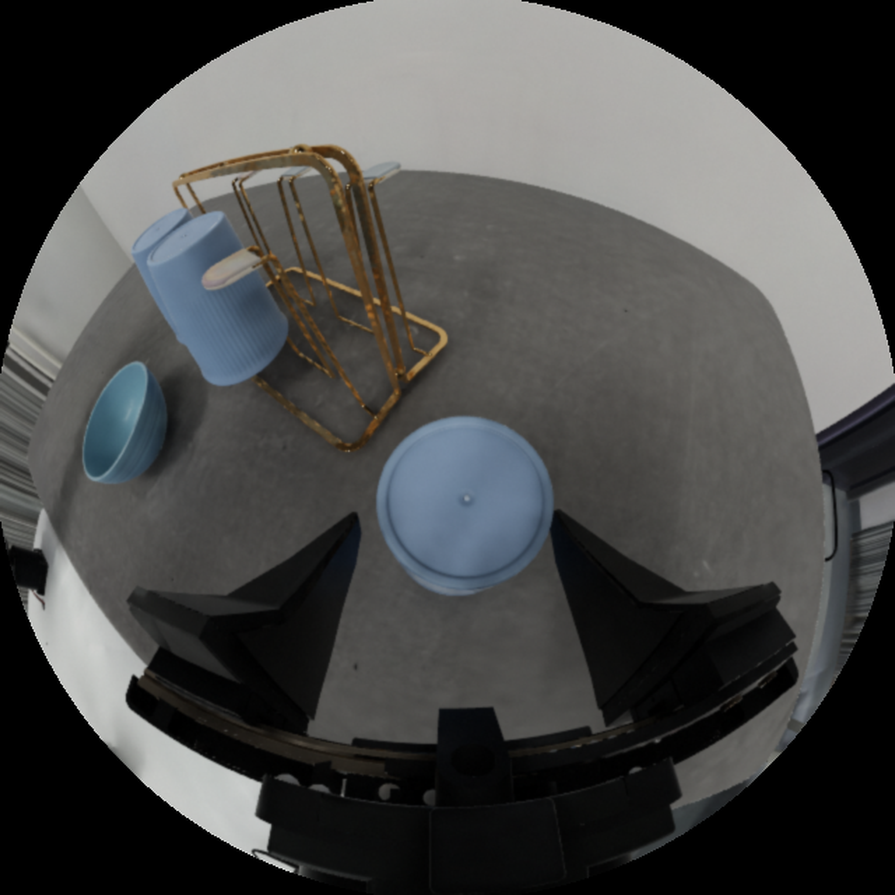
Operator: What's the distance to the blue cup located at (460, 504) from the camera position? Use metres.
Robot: The camera is 0.095 m from the blue cup located at (460, 504).
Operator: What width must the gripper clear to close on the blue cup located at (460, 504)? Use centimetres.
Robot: Probably around 5.6 cm.
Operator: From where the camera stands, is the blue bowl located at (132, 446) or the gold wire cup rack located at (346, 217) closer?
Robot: The nearer one is the gold wire cup rack.
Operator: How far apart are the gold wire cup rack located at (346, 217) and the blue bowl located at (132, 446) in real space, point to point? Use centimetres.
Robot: Around 24.4 cm, point to point.
